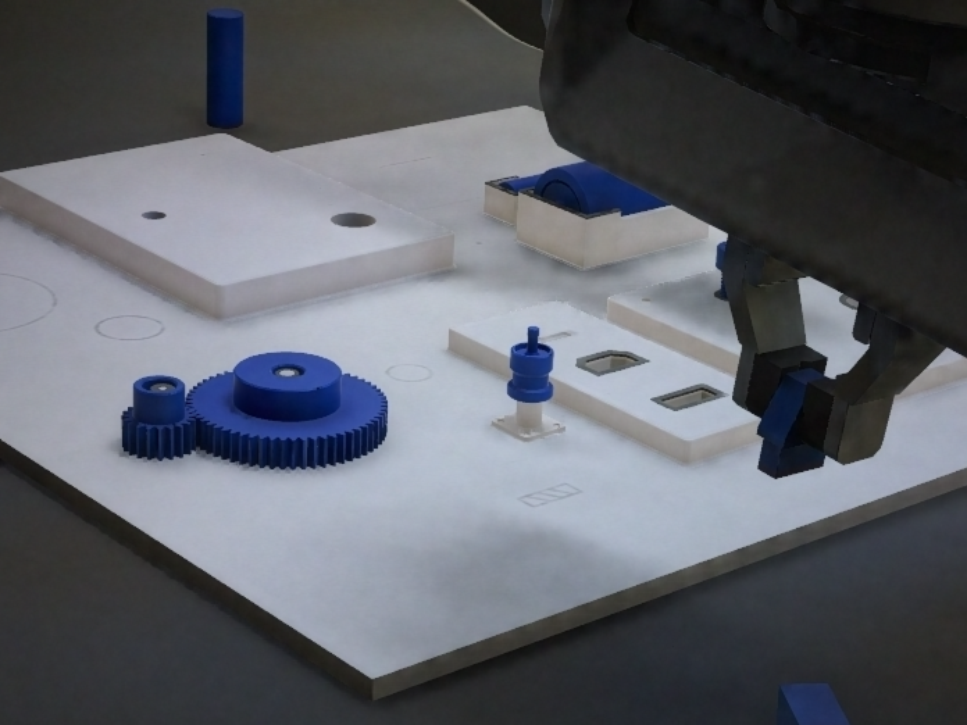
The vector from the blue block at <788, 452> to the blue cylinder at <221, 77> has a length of 51.8 cm.
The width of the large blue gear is 5.9 cm.
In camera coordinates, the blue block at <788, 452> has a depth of 64.4 cm.
